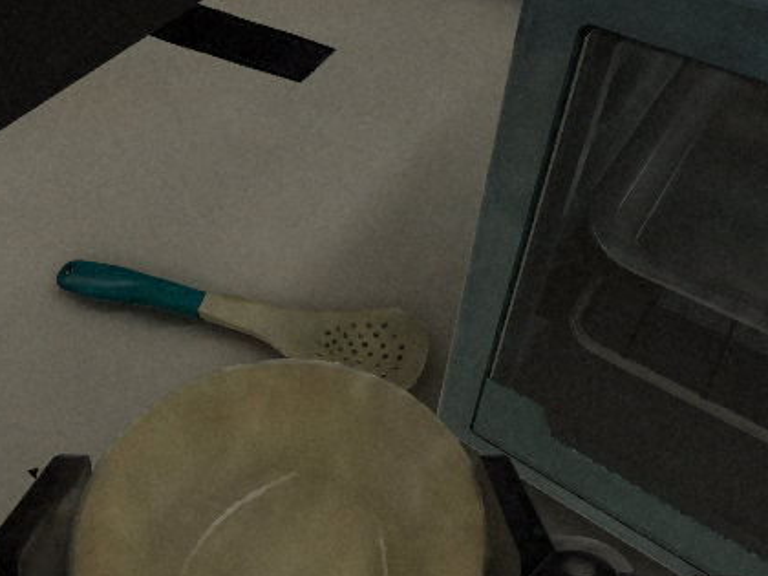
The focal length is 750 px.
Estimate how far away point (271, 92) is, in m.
0.438
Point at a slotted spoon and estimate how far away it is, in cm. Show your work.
Position in the image: (273, 326)
Edges: (81, 259), (426, 356)
Size in the image = sqrt((426 - 81)**2 + (356 - 259)**2) = 358 px
True size ~ 15.6 cm
Depth = focal length * true size / size in the image = 750 * 15.6 / 358 = 32.7 cm
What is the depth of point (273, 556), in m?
0.177
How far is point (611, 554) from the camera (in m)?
0.125
